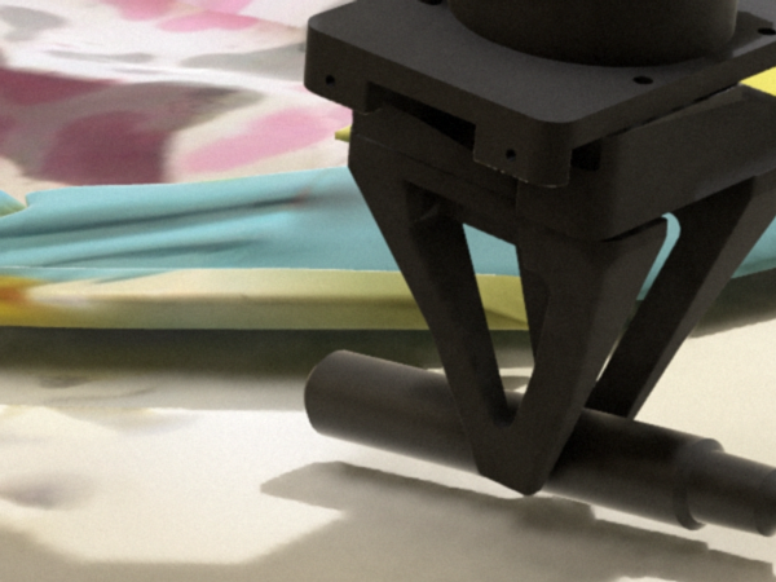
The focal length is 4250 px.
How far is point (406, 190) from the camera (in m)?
0.838
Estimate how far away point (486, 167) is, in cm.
82.1
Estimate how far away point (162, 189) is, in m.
1.049
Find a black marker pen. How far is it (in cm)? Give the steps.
Pixel: (608, 457)
Edges: (677, 527), (700, 435)
Apparent size = √((700 − 677)² + (527 − 435)²) = 95 px
True size ≈ 1.9 cm
Distance = focal length × true size / apparent size = 4250 × 1.9 / 95 = 85.0 cm
